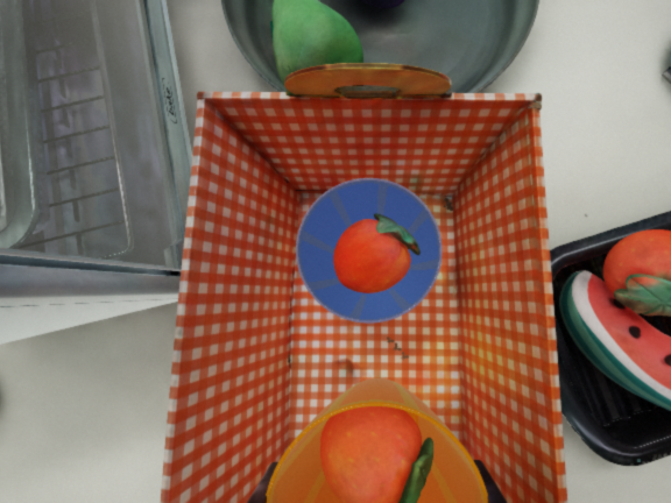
In camera coordinates, the orange-red fruit at x=380, y=256 has a depth of 17.9 cm.
In camera coordinates, the spot at pixel x=659, y=18 has a depth of 23.2 cm.
In camera coordinates, the spot at pixel x=290, y=57 has a depth of 21.2 cm.
